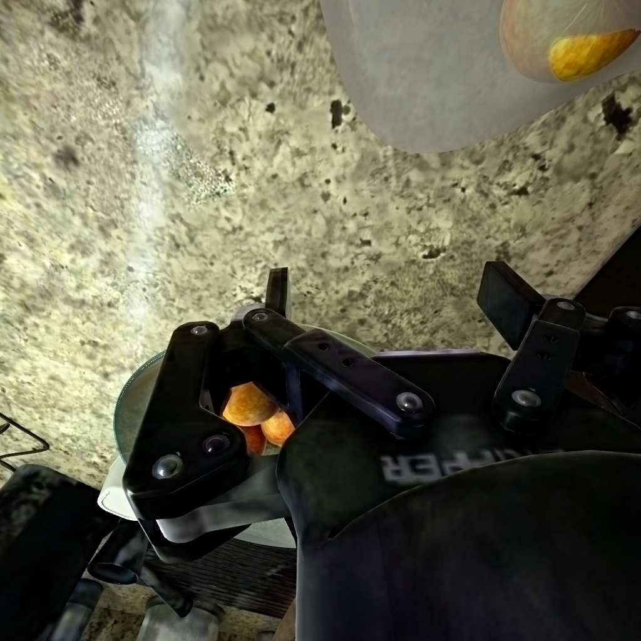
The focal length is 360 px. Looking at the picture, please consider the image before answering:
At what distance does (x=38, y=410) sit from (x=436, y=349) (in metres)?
0.484

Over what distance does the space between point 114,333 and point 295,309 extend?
193mm

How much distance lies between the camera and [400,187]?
0.909 ft

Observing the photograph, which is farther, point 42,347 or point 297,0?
point 42,347

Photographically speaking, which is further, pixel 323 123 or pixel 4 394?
pixel 4 394

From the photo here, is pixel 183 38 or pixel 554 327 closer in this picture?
pixel 554 327

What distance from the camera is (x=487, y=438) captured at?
0.077 metres

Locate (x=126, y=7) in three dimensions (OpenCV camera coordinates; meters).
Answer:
(-0.123, -0.198, 0.227)

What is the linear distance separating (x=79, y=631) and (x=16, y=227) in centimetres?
77.0

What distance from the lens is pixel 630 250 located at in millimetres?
1213

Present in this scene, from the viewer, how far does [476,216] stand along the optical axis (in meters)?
0.286

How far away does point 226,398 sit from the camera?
0.389 feet

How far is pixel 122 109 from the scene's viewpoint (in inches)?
10.19

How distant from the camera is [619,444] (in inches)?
2.95

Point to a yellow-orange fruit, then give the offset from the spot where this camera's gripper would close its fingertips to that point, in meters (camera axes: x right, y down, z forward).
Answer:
(566, 53), offset (0.097, -0.113, 0.010)

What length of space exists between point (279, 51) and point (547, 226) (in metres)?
0.237

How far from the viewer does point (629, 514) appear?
3.7 centimetres

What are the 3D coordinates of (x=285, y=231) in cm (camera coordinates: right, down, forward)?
(-2.9, -7.5, 30.2)
